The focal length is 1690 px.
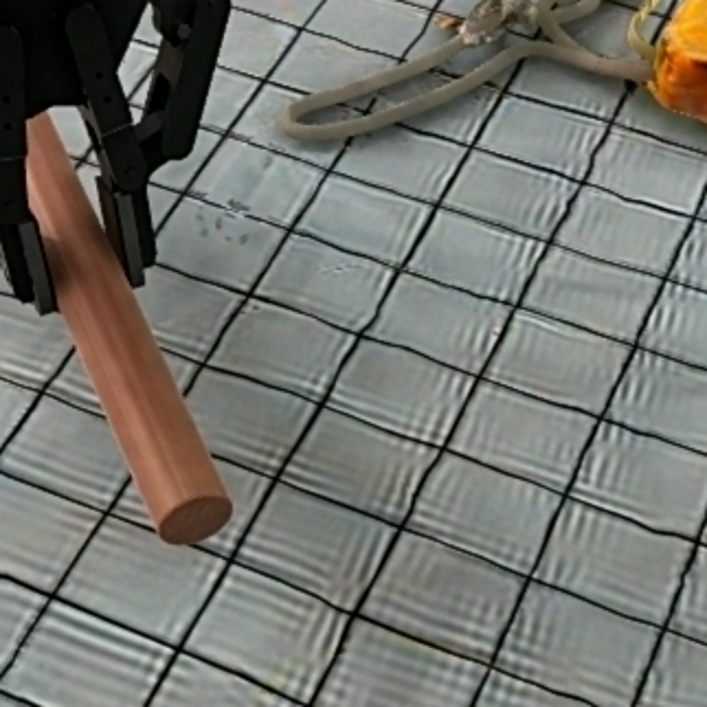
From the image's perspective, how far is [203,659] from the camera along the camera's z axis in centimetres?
55.0

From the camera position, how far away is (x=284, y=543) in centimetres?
58.2

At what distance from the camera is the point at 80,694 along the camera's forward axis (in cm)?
53.9

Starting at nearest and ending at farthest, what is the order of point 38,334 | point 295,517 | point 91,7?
point 91,7
point 295,517
point 38,334

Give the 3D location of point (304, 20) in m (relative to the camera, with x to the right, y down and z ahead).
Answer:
(-0.022, -0.147, 0.764)

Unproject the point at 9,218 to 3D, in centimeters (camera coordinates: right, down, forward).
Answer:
(-11.6, -4.6, 56.9)

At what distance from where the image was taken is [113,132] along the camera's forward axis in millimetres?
570

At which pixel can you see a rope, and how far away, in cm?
(510,9), 74.4 cm

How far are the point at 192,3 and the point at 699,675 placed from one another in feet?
0.909

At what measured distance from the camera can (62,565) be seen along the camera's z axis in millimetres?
571

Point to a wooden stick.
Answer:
(165, 481)

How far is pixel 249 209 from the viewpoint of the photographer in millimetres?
686

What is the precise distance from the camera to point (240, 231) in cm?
67.8

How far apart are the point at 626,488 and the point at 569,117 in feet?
0.631

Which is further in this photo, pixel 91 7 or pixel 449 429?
pixel 449 429

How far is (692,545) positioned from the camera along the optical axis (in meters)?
0.591

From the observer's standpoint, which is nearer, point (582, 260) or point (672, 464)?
point (672, 464)

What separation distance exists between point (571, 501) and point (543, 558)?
0.091 ft

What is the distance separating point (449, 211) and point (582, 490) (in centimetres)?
14.3
